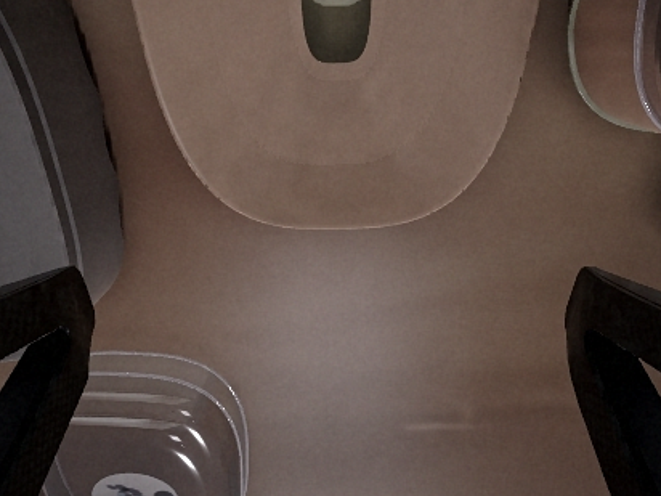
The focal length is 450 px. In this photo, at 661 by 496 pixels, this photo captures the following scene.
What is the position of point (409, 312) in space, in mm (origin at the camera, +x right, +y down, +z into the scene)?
(33, 26, 187)

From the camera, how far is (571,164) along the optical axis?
153 mm

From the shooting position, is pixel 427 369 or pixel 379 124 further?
pixel 427 369

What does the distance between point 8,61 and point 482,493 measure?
282mm

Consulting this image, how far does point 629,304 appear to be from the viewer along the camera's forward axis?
6.9 centimetres

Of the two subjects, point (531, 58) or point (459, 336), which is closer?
point (531, 58)

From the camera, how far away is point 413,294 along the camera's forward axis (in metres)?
0.182

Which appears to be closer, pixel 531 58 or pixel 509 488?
pixel 531 58

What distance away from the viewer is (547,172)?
0.155 meters

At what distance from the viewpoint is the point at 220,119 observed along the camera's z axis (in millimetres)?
116

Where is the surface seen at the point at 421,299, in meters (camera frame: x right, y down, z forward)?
(0.037, 0.020, 0.183)

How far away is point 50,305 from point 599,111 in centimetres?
15.8

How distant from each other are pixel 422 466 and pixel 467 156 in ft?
0.606

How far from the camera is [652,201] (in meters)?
0.161

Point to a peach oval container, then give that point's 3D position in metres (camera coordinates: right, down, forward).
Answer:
(289, 161), at (-0.011, -0.025, 0.125)

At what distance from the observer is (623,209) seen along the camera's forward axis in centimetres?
16.3

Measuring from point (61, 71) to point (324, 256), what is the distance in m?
0.101

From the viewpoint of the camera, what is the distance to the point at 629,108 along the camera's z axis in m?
0.122
